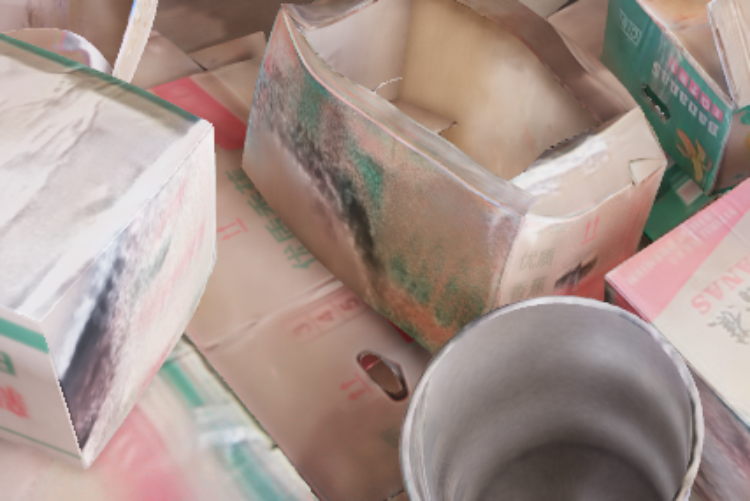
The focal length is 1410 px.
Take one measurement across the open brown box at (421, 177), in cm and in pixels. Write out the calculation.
Real size ≈ 40.1 cm
Opposite edges: (341, 282), (544, 19)
Apparent size = √((544 − 341)² + (282 − 19)²) = 332 px
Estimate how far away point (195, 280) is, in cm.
133.8
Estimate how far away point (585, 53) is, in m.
1.72
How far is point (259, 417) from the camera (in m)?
1.54
